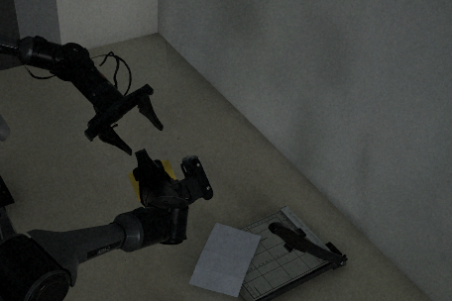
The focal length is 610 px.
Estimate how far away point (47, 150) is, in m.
1.58
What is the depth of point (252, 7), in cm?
160.7
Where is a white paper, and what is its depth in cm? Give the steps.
Pixel: (233, 263)
Edges: (202, 251), (247, 268)
Span in the image = sqrt((247 - 202)^2 + (268 - 251)^2) = 48 px
Actual span ≈ 10.5 cm
Depth = focal length * actual span / span in the image = 610 * 10.5 / 48 = 133.4 cm
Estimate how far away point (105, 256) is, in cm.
132.8
